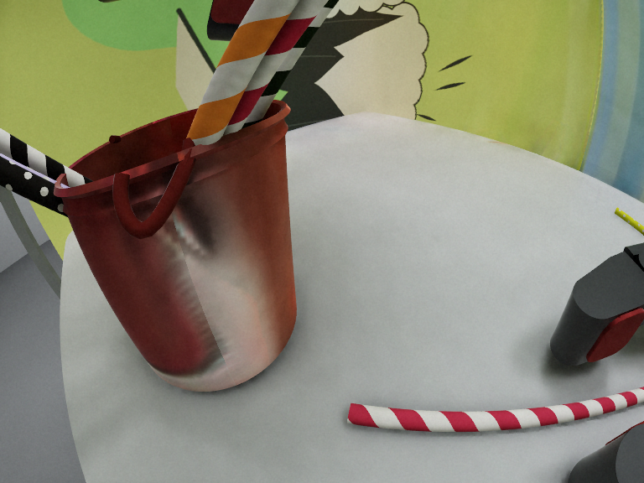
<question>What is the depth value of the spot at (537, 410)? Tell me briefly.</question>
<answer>Roughly 8.0 cm from the viewpoint.</answer>
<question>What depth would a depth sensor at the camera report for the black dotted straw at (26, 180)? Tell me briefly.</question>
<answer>It's about 5.4 cm away.</answer>
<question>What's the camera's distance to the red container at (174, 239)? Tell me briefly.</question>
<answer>7.1 cm or so.</answer>
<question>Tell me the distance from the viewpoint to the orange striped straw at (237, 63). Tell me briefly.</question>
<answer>The camera is 5.2 cm from the orange striped straw at (237, 63).</answer>
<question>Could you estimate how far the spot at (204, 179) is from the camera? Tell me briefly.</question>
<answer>6.8 cm or so.</answer>
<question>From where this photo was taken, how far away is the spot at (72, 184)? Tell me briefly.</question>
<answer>About 8.1 cm from the camera.</answer>
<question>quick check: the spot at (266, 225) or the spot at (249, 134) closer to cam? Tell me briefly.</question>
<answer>The spot at (249, 134), by the look of it.</answer>
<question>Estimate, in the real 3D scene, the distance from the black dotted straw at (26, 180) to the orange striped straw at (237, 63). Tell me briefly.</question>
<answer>The distance is about 8.2 cm.</answer>
